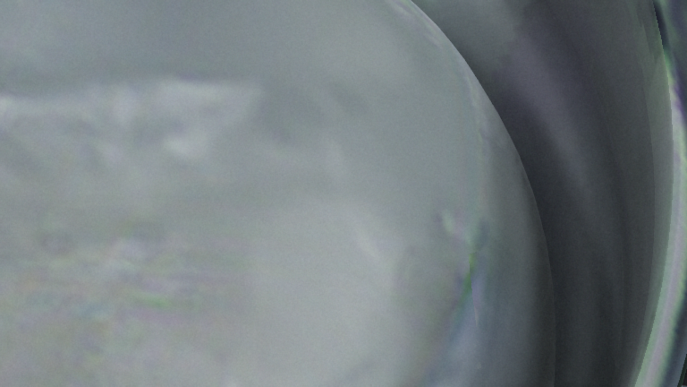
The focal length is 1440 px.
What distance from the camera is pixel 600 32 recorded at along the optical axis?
35.0cm

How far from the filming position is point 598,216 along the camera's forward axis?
38.0 centimetres

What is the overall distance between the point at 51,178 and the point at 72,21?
0.040m

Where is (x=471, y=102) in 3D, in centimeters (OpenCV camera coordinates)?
(3.1, -2.2, 35.1)

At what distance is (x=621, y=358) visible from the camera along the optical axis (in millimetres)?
359

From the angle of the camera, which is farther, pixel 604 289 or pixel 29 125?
pixel 604 289

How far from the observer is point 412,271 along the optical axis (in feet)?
1.039

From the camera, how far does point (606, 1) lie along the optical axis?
334mm

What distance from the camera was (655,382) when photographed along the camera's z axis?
10.43 inches

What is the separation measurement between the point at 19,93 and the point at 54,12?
22mm

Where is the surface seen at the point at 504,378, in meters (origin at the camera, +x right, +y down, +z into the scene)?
(0.036, 0.041, 0.324)

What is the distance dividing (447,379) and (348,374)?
0.022 meters

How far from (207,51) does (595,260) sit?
0.387 ft

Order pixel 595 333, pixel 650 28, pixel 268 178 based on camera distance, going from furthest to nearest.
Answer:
pixel 595 333 > pixel 268 178 > pixel 650 28

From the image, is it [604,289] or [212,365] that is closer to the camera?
[212,365]

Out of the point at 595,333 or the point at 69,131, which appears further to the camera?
the point at 595,333

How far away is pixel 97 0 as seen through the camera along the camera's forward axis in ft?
1.107

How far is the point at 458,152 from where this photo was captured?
33.5cm

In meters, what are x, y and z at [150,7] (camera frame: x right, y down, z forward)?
(-0.045, -0.043, 0.337)

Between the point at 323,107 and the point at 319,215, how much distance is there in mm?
26

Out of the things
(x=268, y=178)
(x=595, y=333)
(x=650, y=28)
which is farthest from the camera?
(x=595, y=333)

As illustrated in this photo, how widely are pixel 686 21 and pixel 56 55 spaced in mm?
141

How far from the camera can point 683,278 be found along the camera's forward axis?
27.1cm
